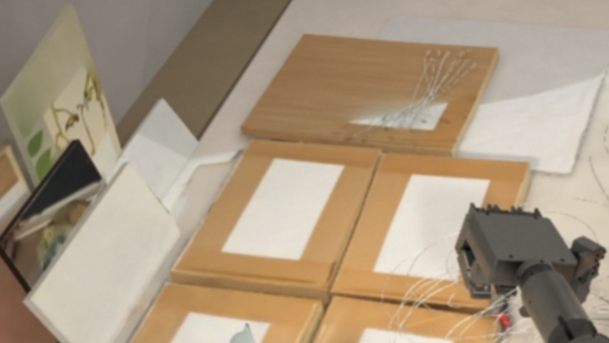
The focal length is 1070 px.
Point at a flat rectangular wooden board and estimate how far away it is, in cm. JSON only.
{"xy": [354, 93], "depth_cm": 192.7}
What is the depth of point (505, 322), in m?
1.472
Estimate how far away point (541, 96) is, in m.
1.892
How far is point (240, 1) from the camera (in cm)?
228.0
